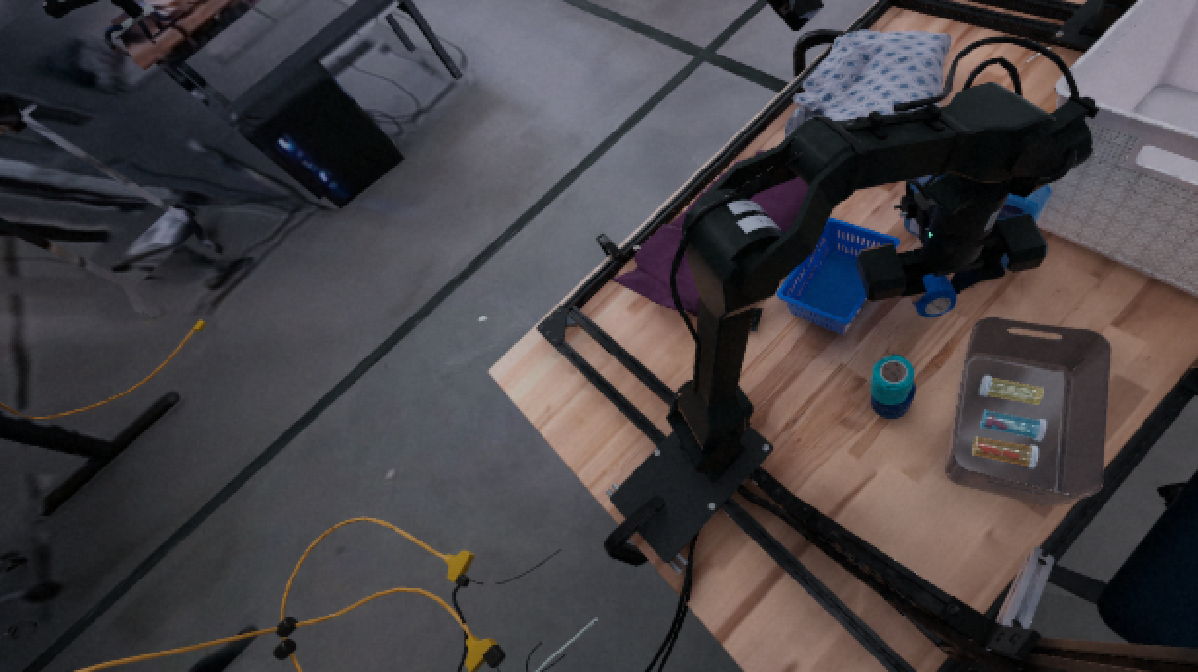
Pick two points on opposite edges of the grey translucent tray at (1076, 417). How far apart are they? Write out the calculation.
True size ~ 20.5 cm
Edge pixels: (1019, 500), (1043, 325)
Size in the image = sqrt((1043 - 1019)**2 + (500 - 325)**2) = 177 px
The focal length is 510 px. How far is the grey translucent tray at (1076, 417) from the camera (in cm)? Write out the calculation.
Depth = focal length * true size / size in the image = 510 * 20.5 / 177 = 59.1 cm
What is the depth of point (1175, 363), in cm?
60.5
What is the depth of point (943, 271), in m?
0.550
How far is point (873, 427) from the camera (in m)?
0.672
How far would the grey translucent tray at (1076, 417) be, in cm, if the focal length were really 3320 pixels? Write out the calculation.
Depth = focal length * true size / size in the image = 3320 * 20.5 / 177 = 384.5 cm
